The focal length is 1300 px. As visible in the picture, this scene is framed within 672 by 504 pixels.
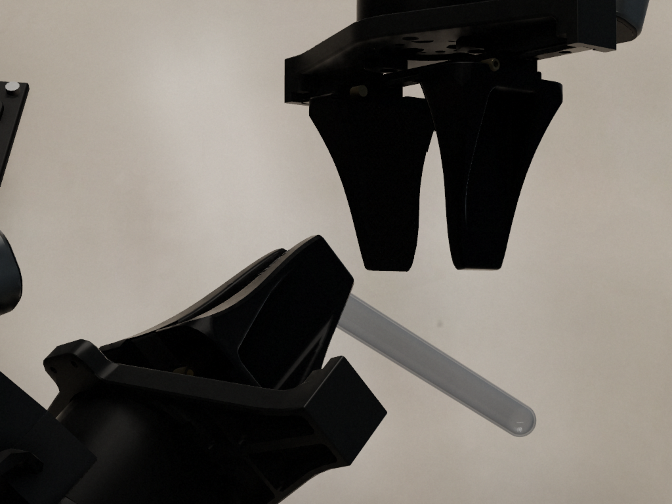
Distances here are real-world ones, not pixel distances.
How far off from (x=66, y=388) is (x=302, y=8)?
0.57 meters

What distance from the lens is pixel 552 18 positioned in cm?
44.0

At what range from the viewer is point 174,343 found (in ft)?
1.22

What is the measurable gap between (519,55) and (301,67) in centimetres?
11.7

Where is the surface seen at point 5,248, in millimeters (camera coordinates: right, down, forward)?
(-83, -1, 325)

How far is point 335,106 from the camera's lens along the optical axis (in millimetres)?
500

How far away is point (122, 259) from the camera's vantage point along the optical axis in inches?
29.25

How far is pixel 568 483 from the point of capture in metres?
0.65

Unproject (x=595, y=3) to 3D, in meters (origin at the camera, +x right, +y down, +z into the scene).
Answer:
(0.086, -0.083, 0.432)

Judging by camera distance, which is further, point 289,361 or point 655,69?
point 655,69

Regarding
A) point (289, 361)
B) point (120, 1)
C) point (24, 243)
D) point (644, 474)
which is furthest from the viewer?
point (120, 1)

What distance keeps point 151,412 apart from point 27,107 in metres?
0.51

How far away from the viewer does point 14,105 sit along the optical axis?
81.9 cm

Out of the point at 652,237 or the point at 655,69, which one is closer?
the point at 652,237

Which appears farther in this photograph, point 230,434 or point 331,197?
point 331,197

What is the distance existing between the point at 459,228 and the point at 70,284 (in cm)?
33.1

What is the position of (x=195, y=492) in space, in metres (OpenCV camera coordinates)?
(-0.038, 0.065, 0.351)

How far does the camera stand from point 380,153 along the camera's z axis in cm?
51.1

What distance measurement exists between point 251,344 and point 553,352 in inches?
13.78

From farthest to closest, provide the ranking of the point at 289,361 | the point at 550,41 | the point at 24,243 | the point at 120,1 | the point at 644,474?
1. the point at 120,1
2. the point at 24,243
3. the point at 644,474
4. the point at 550,41
5. the point at 289,361

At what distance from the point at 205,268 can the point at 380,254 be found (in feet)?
0.82

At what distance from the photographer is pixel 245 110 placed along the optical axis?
2.719ft

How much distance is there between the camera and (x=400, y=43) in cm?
49.3
